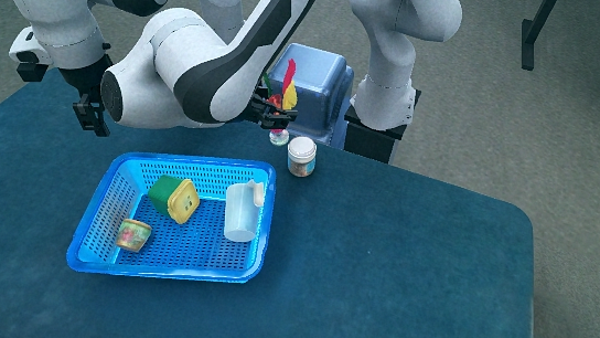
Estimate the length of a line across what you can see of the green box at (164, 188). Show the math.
Physical size ≈ 8.4 cm
Edges: (157, 211), (169, 175)
Size in the image = √((169 - 157)² + (211 - 175)²) = 38 px
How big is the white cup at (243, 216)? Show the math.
Physical size ≈ 12.2 cm
Edges: (242, 241), (245, 183)
Size in the image = √((245 - 242)² + (241 - 183)²) = 58 px
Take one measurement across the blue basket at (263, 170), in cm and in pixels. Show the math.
Physical size ≈ 35.7 cm
Edges: (86, 210), (271, 223)
Size in the image = √((271 - 86)² + (223 - 210)²) = 185 px
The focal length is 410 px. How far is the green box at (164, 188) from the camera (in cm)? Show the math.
Depth = focal length · physical size / size in the image = 410 · 8.4 / 38 = 90.6 cm
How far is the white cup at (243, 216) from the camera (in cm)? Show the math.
Depth = focal length · physical size / size in the image = 410 · 12.2 / 58 = 86.2 cm
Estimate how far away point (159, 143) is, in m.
1.05
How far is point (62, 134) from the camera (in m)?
1.04
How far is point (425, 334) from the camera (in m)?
0.80
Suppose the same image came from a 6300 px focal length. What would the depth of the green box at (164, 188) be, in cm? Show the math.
Depth = focal length · physical size / size in the image = 6300 · 8.4 / 38 = 1392.6 cm
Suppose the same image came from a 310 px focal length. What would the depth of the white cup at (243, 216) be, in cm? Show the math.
Depth = focal length · physical size / size in the image = 310 · 12.2 / 58 = 65.2 cm
